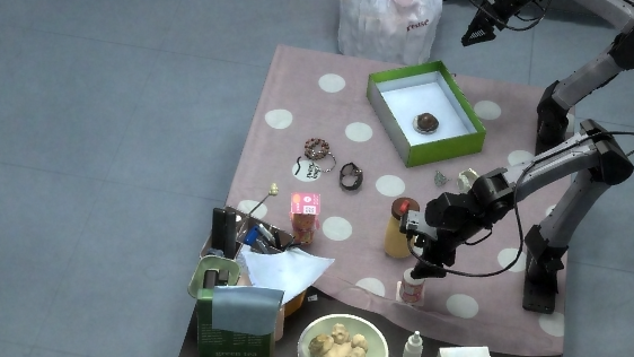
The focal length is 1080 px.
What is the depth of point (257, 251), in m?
2.373
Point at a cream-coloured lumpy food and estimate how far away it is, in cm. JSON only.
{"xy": [346, 355], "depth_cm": 223.4}
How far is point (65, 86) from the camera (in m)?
3.439
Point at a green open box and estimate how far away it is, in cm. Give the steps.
Position in the image: (417, 80)
Edge pixels: (387, 134), (462, 92)
Size in the image = √((462 − 387)² + (134 − 92)²) = 86 px
Physical size ≈ 22.4 cm
Depth = focal length × physical size ÷ size in the image = 1080 × 22.4 ÷ 86 = 281.3 cm
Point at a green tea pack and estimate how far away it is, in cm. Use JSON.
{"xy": [247, 344], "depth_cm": 221.4}
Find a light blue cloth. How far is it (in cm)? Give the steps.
Position in the image: (258, 315)
Edge pixels: (212, 308), (277, 312)
Size in the image = √((277 − 212)² + (312 − 308)²) = 65 px
Physical size ≈ 12.8 cm
Depth = focal length × physical size ÷ size in the image = 1080 × 12.8 ÷ 65 = 212.7 cm
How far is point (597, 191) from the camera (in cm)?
220.6
